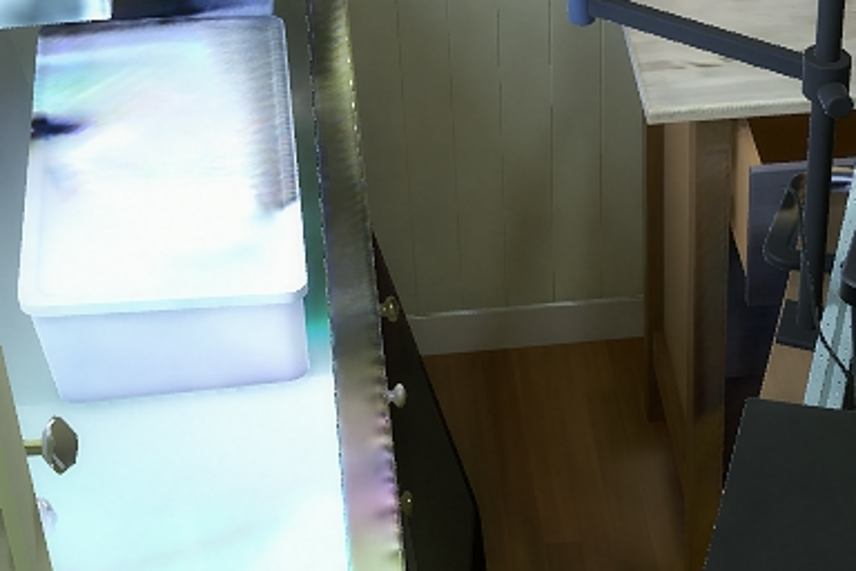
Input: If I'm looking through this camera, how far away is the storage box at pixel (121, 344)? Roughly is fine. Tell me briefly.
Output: The storage box at pixel (121, 344) lies at roughly 2.2 metres from the camera.
